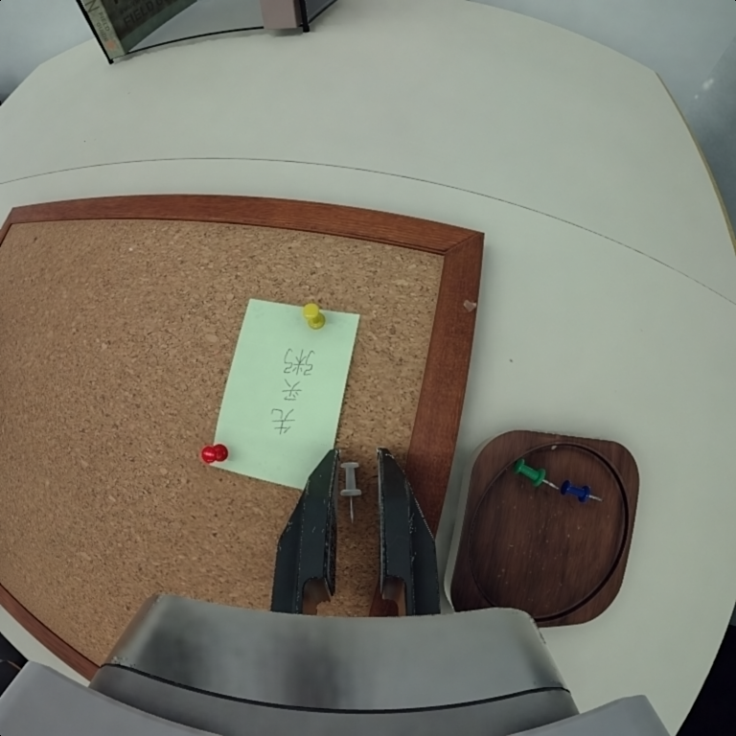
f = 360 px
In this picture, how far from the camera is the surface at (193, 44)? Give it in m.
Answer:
About 0.259 metres from the camera.
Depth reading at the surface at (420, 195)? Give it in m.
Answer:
It's 0.188 metres away.
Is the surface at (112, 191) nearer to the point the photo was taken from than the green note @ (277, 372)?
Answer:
Nope
